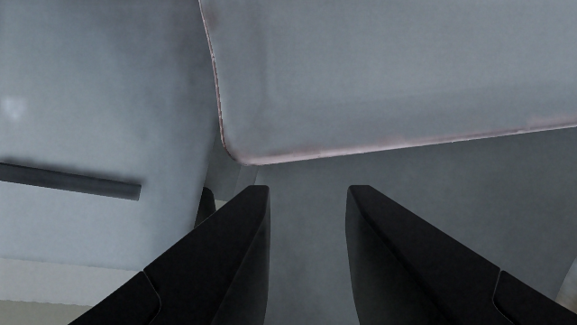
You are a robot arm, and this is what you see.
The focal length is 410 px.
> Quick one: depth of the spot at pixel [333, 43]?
Estimated at 17 centimetres.
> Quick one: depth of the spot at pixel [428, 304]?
Estimated at 4 centimetres.
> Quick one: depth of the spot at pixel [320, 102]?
Estimated at 17 centimetres.
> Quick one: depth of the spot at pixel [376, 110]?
Estimated at 18 centimetres.
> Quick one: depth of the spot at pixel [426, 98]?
Estimated at 18 centimetres.
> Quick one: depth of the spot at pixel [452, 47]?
Estimated at 18 centimetres.
